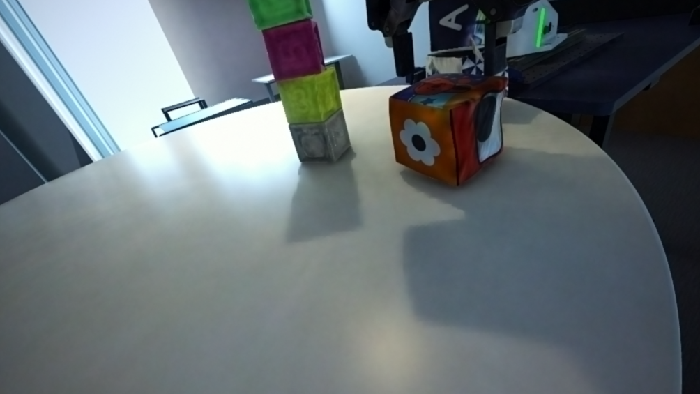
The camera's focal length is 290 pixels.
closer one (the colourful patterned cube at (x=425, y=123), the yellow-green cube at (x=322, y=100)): the colourful patterned cube
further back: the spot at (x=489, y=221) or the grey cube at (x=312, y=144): the grey cube at (x=312, y=144)
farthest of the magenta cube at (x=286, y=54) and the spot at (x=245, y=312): the magenta cube at (x=286, y=54)
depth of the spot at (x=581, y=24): 1018 millimetres
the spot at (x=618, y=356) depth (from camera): 129 millimetres
